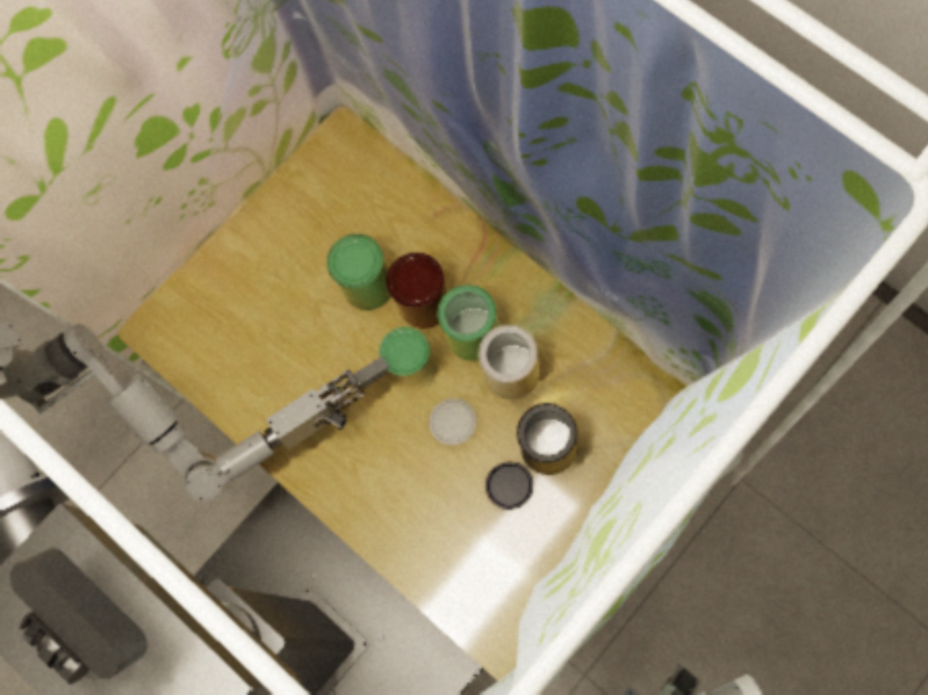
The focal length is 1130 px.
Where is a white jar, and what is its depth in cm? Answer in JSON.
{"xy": [511, 371], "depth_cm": 208.5}
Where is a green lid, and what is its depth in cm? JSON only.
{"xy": [408, 348], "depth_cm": 195.0}
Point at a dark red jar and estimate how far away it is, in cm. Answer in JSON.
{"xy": [414, 317], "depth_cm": 205.7}
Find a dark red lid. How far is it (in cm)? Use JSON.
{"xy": [422, 284], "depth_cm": 199.9}
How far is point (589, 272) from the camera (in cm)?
177.0
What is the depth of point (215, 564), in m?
2.314
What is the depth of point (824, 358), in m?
2.823
